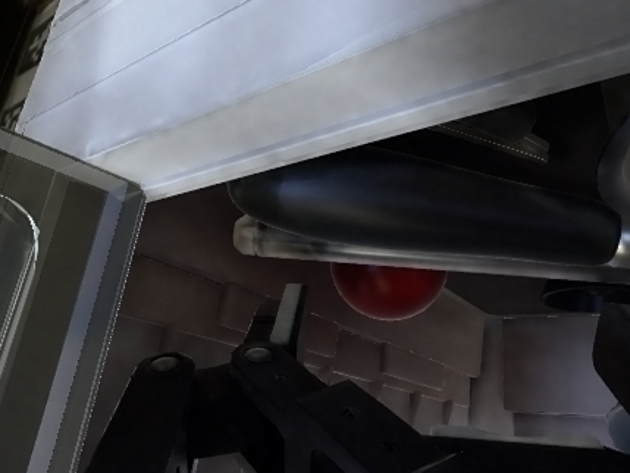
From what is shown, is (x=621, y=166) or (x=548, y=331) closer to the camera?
(x=621, y=166)

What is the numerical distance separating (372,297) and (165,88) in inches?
4.00

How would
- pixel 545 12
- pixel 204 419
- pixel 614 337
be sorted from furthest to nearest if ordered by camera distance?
pixel 614 337
pixel 204 419
pixel 545 12

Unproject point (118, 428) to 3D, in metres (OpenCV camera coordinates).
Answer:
(-0.033, 0.032, 0.089)

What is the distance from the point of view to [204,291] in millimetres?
162

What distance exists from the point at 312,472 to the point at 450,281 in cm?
18.2

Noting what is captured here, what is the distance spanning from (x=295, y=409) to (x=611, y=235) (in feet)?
0.258

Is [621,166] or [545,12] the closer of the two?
[545,12]

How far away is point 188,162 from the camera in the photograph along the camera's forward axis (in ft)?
0.282

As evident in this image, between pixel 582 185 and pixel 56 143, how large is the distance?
0.457 ft

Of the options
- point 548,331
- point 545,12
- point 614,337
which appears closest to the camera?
point 545,12

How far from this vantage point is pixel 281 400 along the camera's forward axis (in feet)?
0.320

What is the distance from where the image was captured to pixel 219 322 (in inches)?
6.43

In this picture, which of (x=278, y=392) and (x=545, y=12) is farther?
(x=278, y=392)

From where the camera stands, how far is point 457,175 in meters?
0.120

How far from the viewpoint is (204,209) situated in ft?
0.520

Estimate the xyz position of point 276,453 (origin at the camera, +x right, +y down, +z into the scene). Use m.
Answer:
(-0.008, 0.046, 0.112)

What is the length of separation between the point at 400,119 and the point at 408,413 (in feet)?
0.712

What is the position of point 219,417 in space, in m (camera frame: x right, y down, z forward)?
(-0.019, 0.037, 0.107)

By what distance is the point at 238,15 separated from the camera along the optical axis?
75 mm

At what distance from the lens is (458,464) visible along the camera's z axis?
7.4cm

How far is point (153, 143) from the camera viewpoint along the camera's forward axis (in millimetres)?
81

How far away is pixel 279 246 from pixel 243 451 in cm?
5.5
